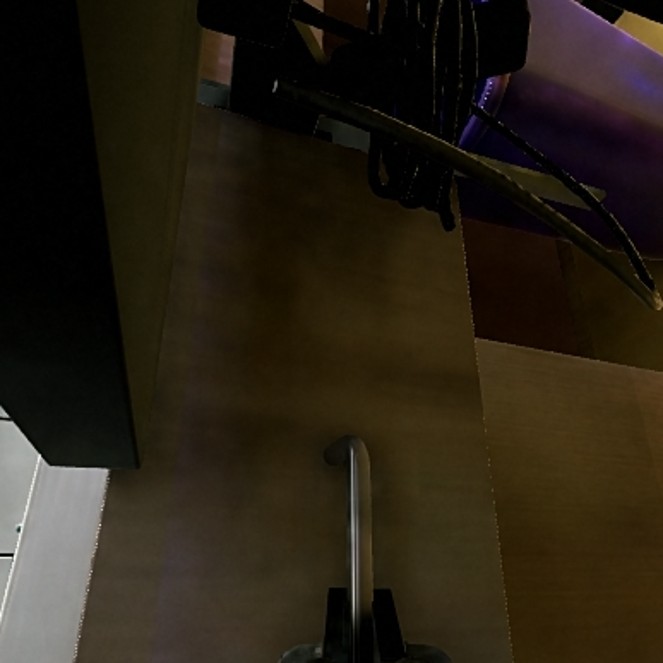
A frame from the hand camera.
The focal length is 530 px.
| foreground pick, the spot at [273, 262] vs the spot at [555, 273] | spot at [273, 262] |
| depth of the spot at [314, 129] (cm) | 29.7 |
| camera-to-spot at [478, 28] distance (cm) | 24.5 |
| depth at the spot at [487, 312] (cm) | 104.0 |
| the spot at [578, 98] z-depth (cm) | 66.1 |
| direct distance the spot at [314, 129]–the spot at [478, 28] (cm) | 9.7 |
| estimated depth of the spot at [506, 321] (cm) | 104.8 |
